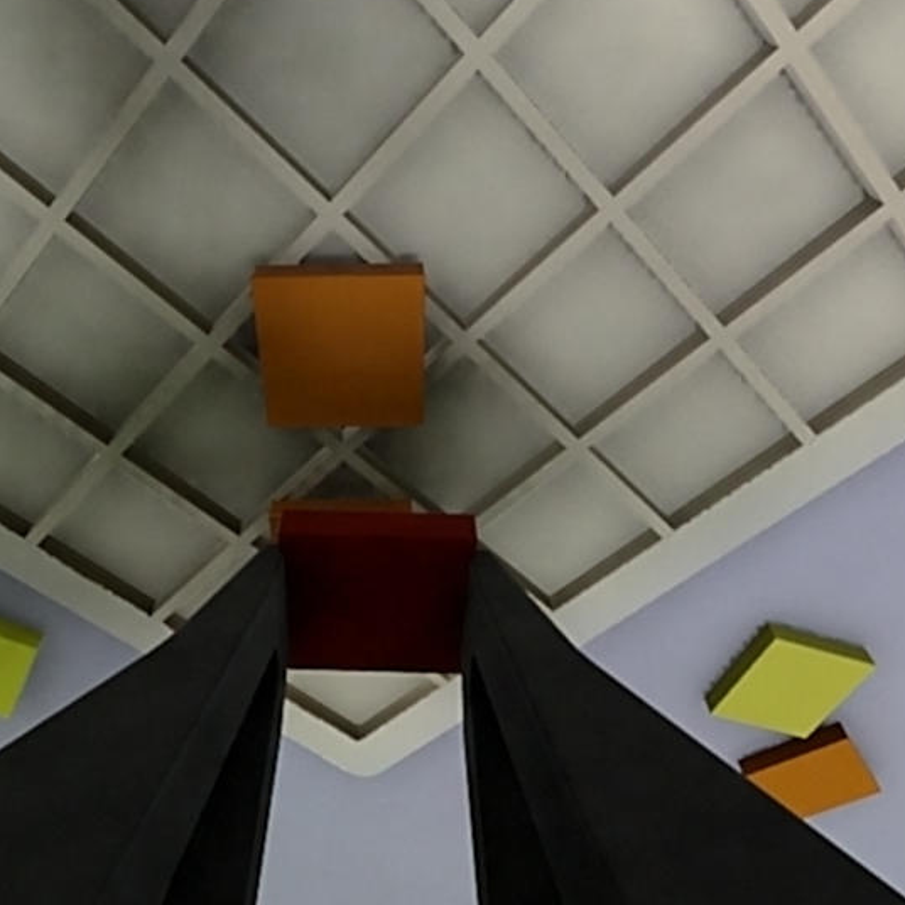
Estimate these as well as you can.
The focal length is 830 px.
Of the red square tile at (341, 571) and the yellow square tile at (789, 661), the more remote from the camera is the yellow square tile.
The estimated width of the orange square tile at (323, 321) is 2.6 cm.
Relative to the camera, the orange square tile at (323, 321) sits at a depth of 12.6 cm.
